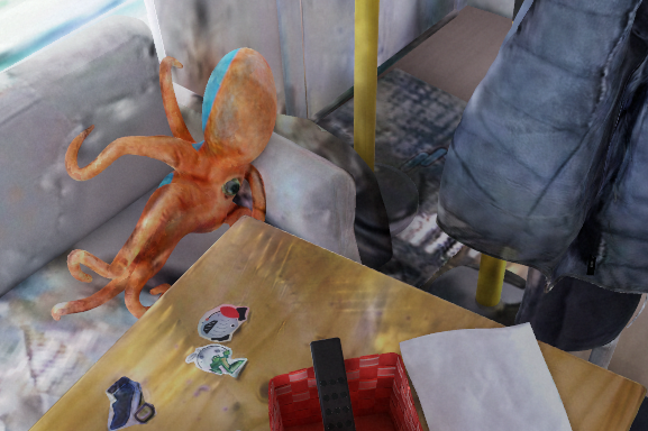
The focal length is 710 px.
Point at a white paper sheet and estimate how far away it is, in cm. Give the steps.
Location: (486, 375)
Edge pixels: (424, 416), (550, 372)
Apparent size = √((550 − 424)² + (416 − 372)²) = 133 px
True size ≈ 13.7 cm
Distance = focal length × true size ÷ apparent size = 710 × 13.7 ÷ 133 = 73.1 cm
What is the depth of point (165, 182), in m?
1.54
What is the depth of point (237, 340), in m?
0.79
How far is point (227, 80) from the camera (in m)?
1.38
